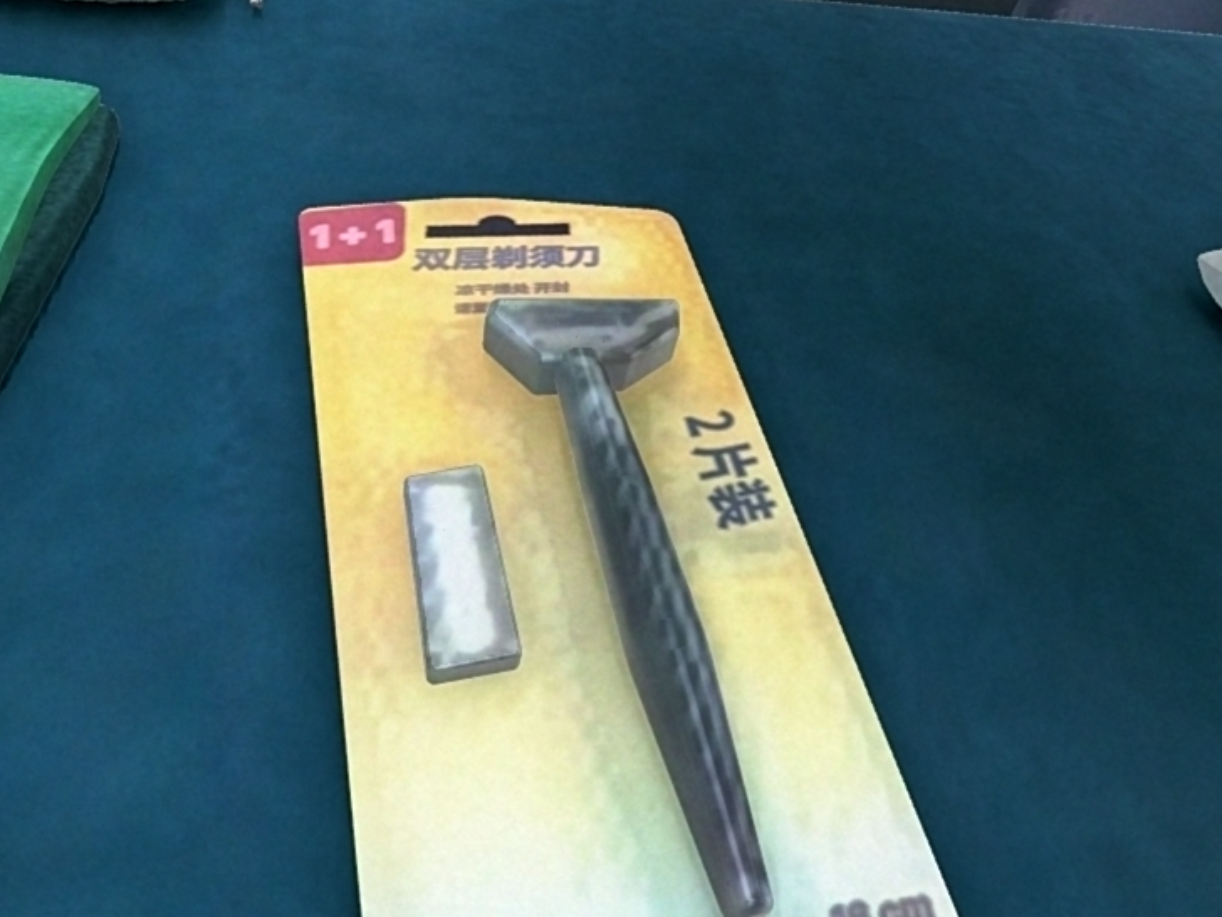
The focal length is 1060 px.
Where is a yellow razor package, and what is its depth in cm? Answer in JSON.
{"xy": [667, 754], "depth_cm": 17.2}
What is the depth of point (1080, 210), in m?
0.325
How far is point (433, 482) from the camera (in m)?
0.203
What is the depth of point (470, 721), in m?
0.178
